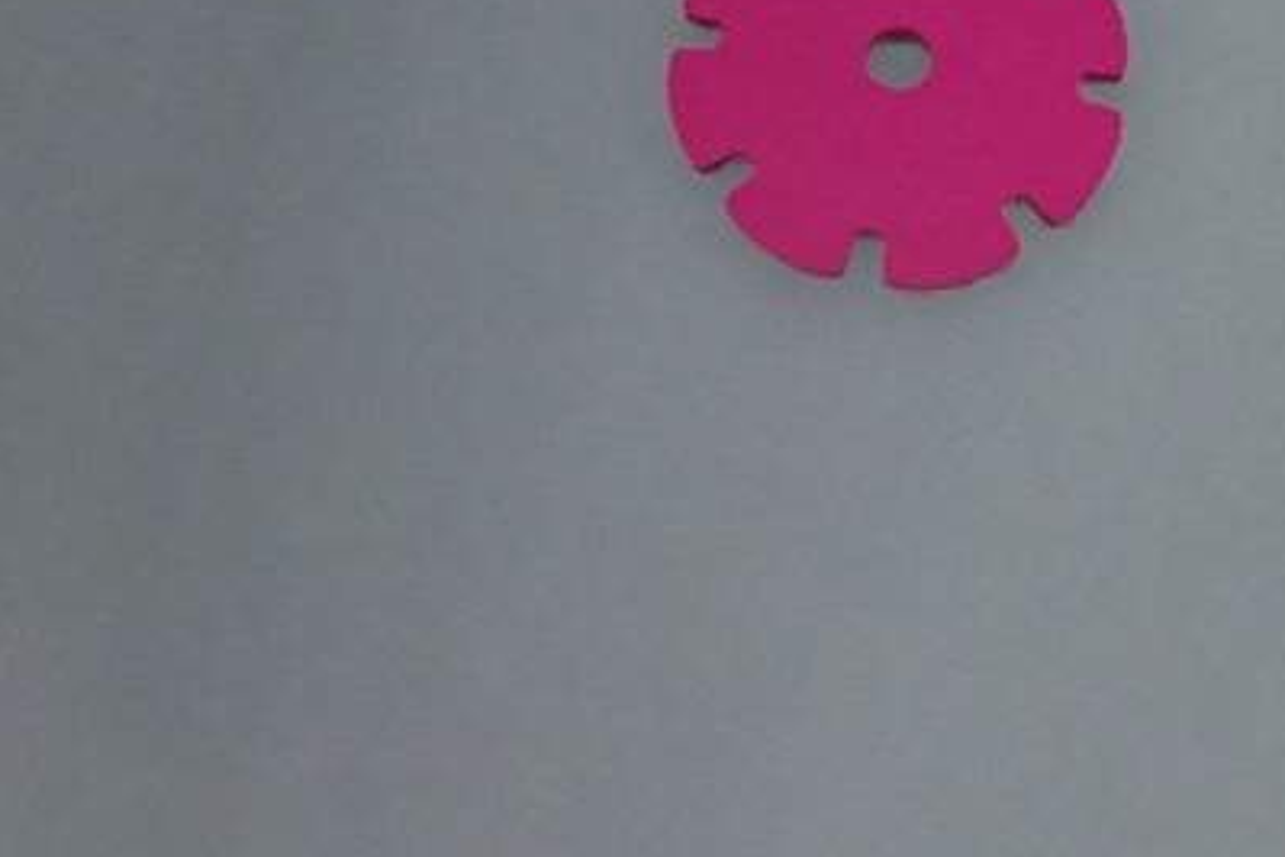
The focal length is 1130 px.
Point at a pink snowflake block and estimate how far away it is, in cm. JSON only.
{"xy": [800, 98], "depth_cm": 7.9}
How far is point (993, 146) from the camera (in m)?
0.076
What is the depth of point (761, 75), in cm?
8.0
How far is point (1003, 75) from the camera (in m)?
0.077
